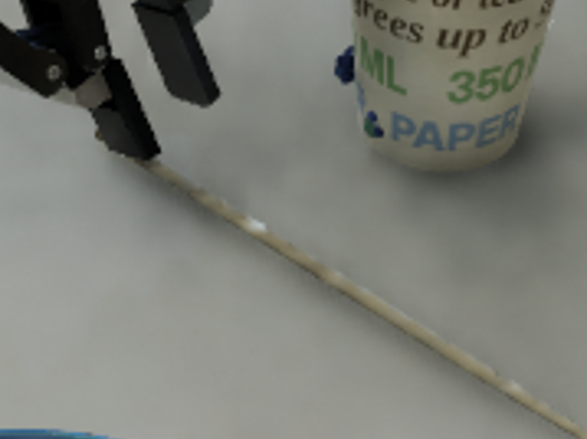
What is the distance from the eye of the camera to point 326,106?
83.1 cm

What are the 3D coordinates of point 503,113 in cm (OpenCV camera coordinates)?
(7.2, -3.6, 79.3)

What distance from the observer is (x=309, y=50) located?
857 millimetres

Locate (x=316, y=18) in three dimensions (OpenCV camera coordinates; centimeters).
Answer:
(0.9, -7.6, 87.3)

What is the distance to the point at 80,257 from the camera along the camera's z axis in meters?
0.76

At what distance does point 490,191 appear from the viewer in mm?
798

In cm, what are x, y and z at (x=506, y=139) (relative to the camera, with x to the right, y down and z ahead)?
(7.4, -2.8, 80.8)

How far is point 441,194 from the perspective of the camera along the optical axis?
0.80 m

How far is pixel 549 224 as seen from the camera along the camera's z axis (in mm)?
786

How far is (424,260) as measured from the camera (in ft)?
2.52

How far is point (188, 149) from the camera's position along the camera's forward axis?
0.81 metres

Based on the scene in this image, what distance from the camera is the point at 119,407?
0.71 metres
